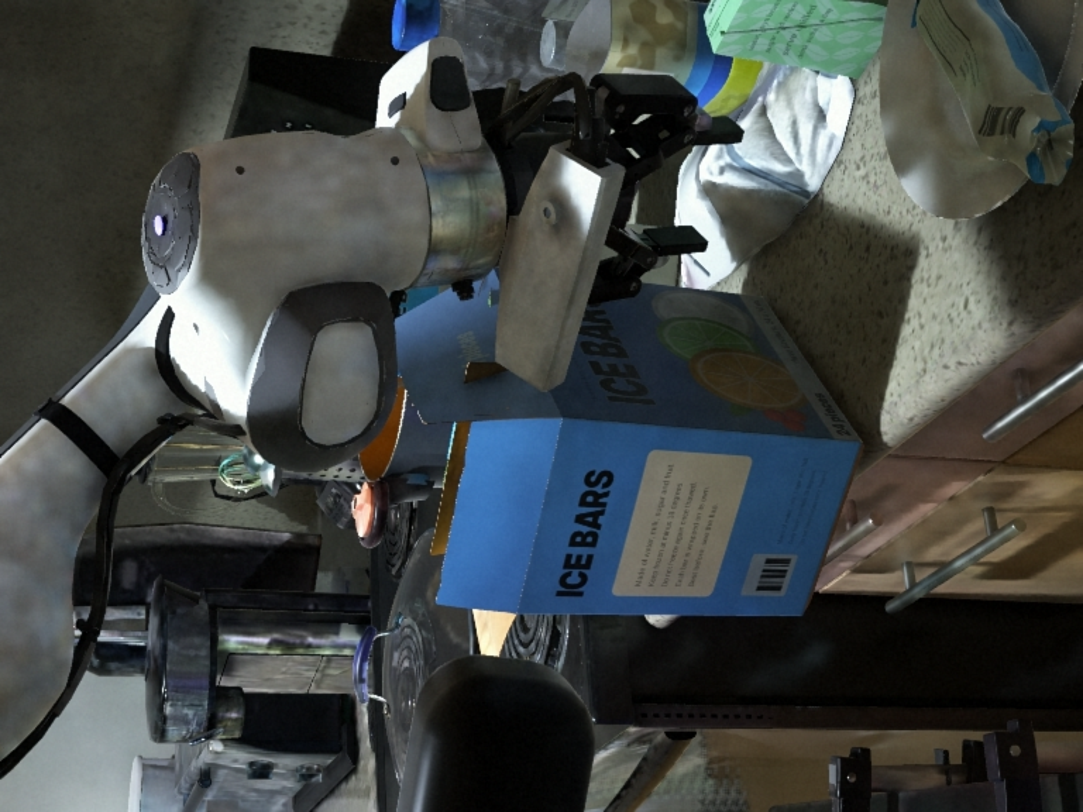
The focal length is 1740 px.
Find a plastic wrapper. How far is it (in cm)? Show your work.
Pixel: (1013, 100)
Edges: (961, 107), (1040, 63)
Span in pixels = √((1040 - 961)² + (107 - 63)²) = 90 px
Physical span ≈ 4.7 cm
Distance from the camera = focal length × physical span / span in pixels = 1740 × 4.7 / 90 = 90.9 cm
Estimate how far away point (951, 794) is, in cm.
115.7
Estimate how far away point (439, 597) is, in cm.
110.7
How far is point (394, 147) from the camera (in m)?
0.905
